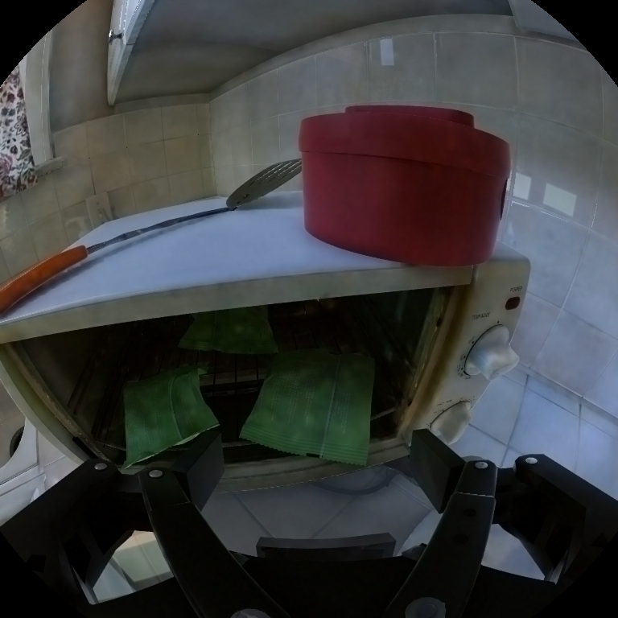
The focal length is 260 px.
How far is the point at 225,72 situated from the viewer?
1.377ft

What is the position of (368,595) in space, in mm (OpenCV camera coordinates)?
(10, 49, 25)

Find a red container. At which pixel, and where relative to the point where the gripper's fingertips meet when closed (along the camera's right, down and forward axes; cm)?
[458,174], offset (5.3, -11.7, -3.6)

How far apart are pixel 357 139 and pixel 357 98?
360 millimetres

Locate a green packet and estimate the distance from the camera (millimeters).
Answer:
[152,405], 168 millimeters

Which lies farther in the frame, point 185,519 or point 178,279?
point 178,279

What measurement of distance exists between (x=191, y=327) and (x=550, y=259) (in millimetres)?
409

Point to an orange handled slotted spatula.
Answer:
[65, 258]

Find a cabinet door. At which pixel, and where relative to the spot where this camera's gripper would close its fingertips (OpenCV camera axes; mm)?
(112,92), offset (-454, -560, 213)

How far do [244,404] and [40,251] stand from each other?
73.1 centimetres

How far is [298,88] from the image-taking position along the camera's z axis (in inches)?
14.88

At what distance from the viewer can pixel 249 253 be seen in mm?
112

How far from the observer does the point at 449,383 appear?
15.3cm

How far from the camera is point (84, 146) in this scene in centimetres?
41.0

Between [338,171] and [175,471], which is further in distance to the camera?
[338,171]

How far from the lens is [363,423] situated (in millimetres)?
168

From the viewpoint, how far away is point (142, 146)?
530mm

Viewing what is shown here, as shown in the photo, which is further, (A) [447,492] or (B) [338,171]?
(B) [338,171]

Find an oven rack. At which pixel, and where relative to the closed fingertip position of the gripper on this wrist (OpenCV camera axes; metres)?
(103,442), offset (-0.171, 0.043, 0.032)

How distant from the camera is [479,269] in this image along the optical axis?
11.3 cm

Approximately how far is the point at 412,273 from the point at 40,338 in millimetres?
236

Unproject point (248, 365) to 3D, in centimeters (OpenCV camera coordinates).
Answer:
(-7.0, 6.5, 29.0)
